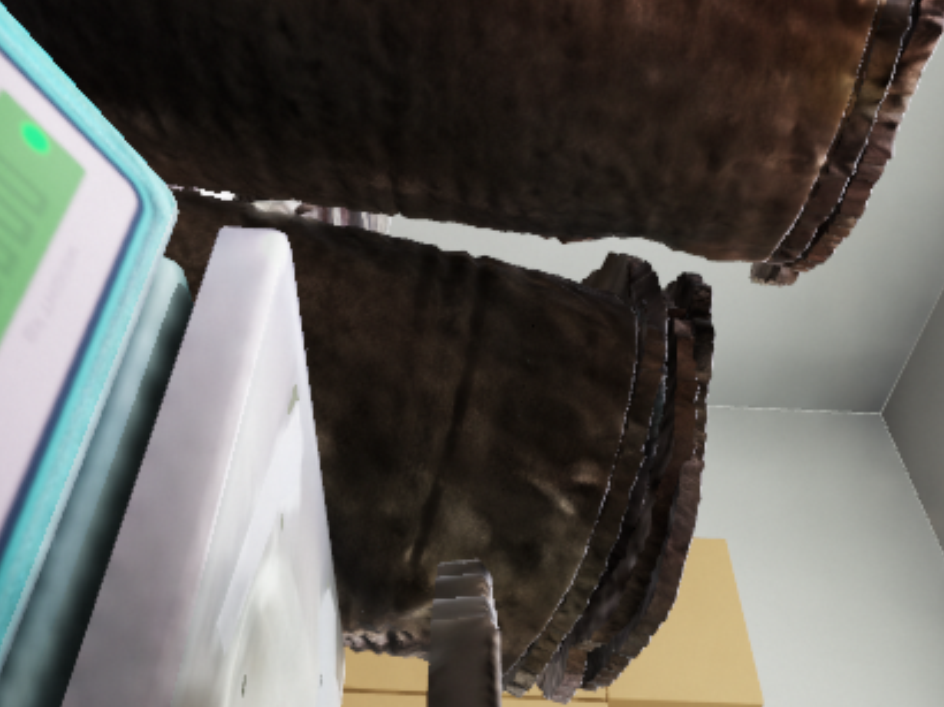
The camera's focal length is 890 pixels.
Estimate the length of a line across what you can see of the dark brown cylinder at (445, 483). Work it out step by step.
Physical span ≈ 18.6 cm
Edge pixels: (407, 658), (495, 257)
Span in the image = √((495 - 407)² + (658 - 257)²) = 411 px
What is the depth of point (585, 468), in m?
0.347
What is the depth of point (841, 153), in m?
0.316
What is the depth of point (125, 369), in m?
0.186
